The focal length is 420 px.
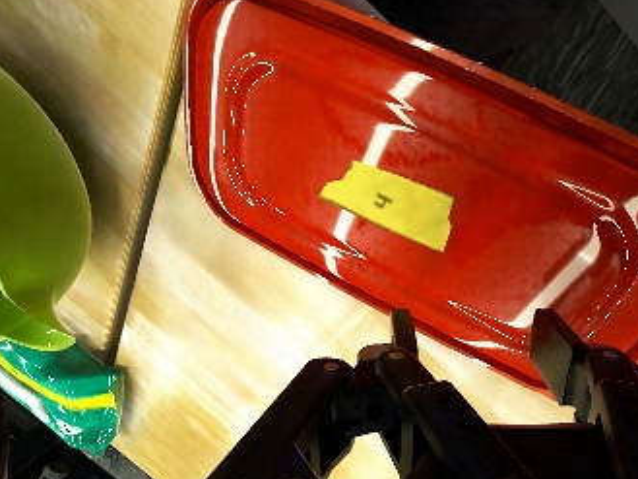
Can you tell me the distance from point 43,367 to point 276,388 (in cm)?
24.1

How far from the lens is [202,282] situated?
30.7cm

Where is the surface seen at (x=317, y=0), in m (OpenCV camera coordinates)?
(0.003, -0.083, 0.175)

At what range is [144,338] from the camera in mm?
387

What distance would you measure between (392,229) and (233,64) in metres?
0.096

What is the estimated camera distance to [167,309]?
34.6 cm

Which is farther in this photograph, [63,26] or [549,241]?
[63,26]

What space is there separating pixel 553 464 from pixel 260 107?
0.589 ft

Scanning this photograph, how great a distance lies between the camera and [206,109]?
0.222 m

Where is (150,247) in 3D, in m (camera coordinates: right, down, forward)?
(-0.112, 0.012, 0.321)

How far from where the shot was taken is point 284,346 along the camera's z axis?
0.290 meters

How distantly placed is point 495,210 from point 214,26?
138mm

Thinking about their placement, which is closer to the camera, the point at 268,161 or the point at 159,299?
the point at 268,161

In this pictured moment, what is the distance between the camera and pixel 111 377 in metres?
0.431

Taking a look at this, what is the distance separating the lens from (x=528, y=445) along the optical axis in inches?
3.05

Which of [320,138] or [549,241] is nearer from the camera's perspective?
[549,241]

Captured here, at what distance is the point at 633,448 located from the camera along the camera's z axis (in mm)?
64
